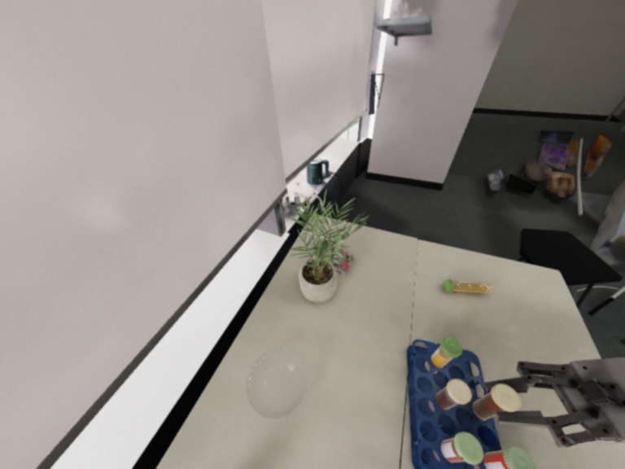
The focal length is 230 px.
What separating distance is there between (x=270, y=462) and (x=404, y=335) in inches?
14.75

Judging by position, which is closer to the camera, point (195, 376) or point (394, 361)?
point (394, 361)

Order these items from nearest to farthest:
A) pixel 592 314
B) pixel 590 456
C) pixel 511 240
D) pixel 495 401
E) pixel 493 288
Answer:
pixel 495 401 → pixel 590 456 → pixel 493 288 → pixel 592 314 → pixel 511 240

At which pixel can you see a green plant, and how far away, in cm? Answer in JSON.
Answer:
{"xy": [311, 276], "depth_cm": 60.1}

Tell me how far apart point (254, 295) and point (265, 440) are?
75.0 centimetres

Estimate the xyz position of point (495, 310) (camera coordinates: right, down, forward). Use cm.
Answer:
(48.3, 20.1, 59.6)

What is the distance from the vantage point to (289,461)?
40.5cm

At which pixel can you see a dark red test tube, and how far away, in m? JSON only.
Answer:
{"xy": [489, 409], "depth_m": 0.370}

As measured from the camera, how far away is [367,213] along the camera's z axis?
7.056 ft

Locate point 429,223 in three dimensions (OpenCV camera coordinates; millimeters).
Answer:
(1045, -98, 2018)

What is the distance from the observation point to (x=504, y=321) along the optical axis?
575 millimetres

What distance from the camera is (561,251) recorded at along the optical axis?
1.170 m

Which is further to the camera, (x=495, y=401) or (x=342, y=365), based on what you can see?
(x=342, y=365)

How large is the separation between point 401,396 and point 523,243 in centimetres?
125.3

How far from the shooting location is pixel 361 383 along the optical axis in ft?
1.602

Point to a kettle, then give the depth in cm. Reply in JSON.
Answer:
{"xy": [315, 176], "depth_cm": 171.5}

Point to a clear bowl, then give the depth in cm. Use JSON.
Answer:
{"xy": [283, 374], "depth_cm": 50.4}

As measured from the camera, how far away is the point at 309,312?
0.612 m

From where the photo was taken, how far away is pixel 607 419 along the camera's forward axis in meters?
0.303

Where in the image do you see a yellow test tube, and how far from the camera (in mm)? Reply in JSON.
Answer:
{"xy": [465, 287], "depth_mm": 620}

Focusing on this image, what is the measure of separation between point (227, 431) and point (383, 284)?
49.9cm

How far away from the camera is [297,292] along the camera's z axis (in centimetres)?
65.7
